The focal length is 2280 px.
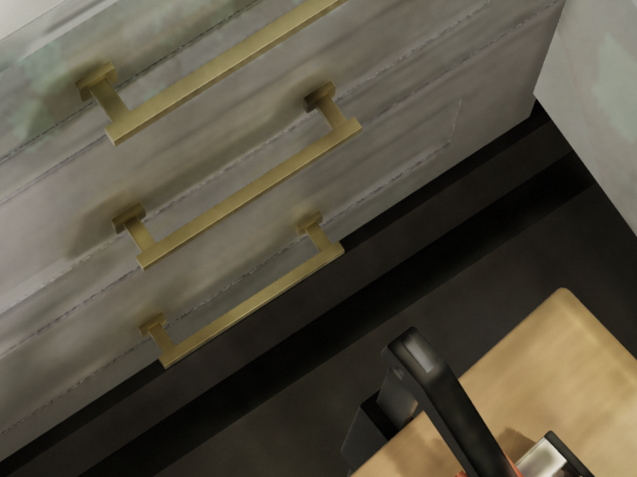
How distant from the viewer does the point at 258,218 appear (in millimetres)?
1433

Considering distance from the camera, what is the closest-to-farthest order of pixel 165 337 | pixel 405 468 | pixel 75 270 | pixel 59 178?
pixel 405 468 < pixel 59 178 < pixel 75 270 < pixel 165 337

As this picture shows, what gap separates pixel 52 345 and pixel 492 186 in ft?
1.66

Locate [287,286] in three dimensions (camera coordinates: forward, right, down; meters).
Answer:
(1.508, -0.020, 0.032)

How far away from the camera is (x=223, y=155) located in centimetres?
126.2

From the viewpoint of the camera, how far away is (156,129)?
44.85 inches

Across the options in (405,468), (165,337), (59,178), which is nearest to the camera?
(405,468)

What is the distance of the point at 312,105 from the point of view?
126.0cm

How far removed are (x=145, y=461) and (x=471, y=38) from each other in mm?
519

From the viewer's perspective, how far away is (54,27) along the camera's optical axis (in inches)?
34.42

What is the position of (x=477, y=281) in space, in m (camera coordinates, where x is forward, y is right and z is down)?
(1.770, 0.124, 0.033)

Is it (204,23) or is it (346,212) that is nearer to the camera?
(204,23)

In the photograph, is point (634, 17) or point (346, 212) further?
point (346, 212)

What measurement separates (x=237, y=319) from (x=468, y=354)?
307mm

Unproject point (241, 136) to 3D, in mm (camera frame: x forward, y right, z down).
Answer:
(1249, -42, -56)

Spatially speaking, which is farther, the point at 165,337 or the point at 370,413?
the point at 165,337

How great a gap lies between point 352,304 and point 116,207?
1.838 feet

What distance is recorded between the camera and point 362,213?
161.2 cm

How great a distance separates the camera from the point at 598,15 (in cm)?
95.5

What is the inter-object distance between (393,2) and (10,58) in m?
0.36

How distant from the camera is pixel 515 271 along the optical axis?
177.2cm

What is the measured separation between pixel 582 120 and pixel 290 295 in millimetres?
727

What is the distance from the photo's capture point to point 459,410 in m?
0.93
